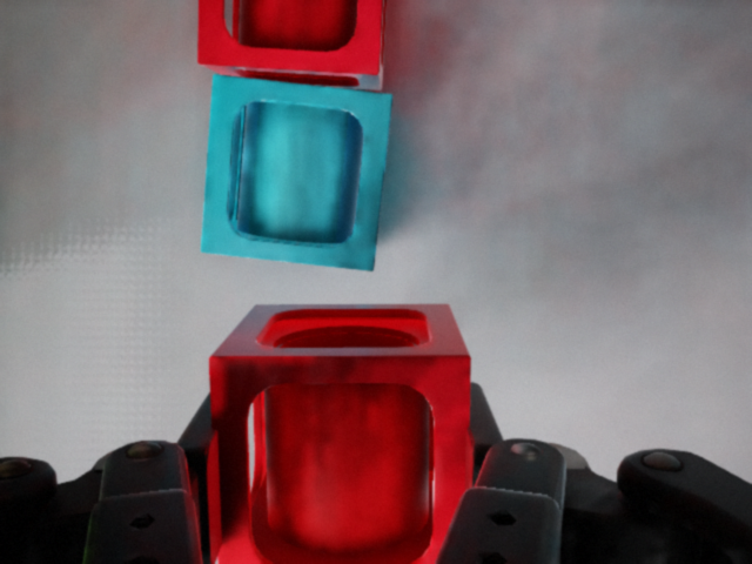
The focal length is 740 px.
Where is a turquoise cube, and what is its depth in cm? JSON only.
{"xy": [313, 201], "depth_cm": 19.4}
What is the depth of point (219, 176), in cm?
18.7
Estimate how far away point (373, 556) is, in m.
0.138
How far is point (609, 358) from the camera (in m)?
0.241
